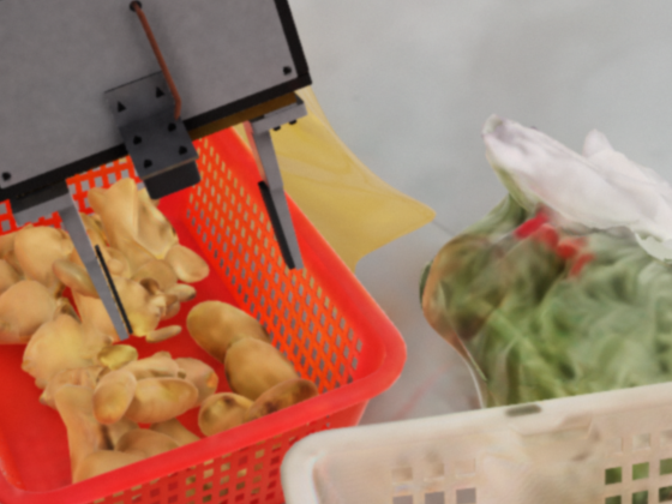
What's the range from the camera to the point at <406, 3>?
About 126.6 cm.
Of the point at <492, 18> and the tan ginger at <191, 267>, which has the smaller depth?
The tan ginger at <191, 267>.
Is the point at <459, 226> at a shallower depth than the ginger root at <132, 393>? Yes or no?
No.
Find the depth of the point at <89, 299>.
About 88.8 cm.
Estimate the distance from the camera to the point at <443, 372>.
About 90.5 cm.
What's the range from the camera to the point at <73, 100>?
About 60.6 cm.
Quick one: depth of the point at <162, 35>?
About 60.7 cm.
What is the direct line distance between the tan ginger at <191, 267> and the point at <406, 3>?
About 44.9 cm.
